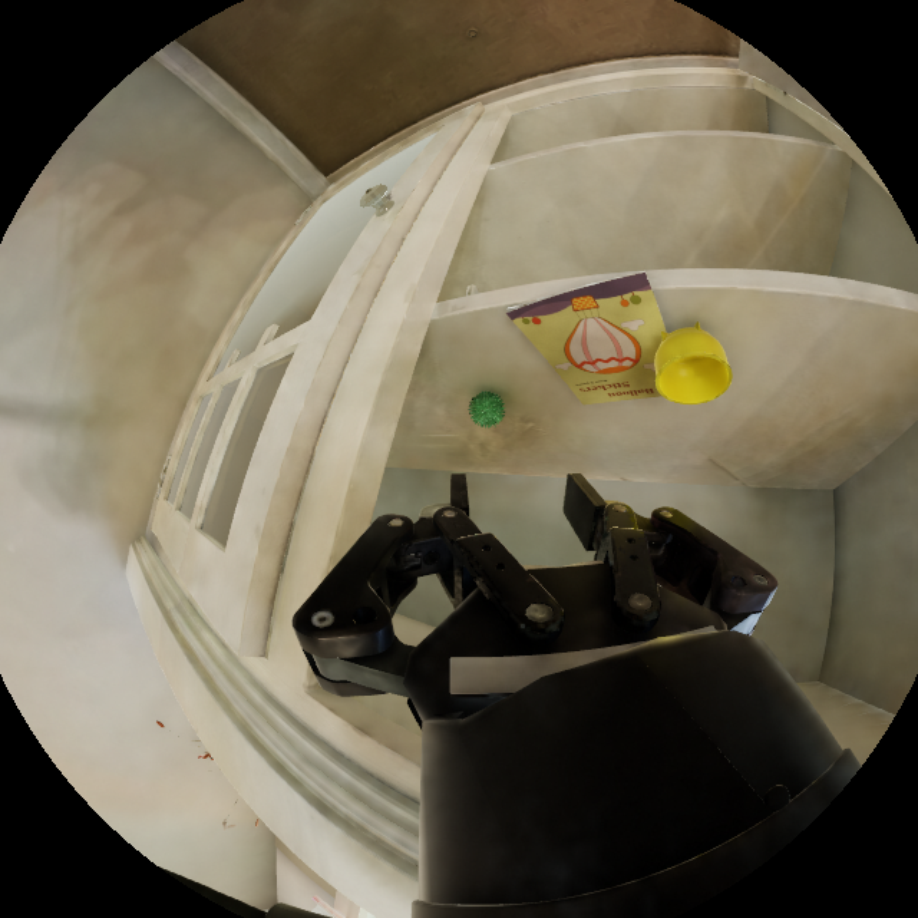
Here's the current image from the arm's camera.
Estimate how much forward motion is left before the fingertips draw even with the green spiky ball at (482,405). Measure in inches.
Around 8 inches to go.
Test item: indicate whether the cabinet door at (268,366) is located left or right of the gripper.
Looks like left.
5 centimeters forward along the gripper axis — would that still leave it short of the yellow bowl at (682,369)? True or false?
True.
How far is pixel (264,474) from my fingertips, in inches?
7 inches, roughly.
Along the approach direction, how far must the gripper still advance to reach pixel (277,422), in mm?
About 77 millimeters along the axis.
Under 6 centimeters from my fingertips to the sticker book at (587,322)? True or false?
False.
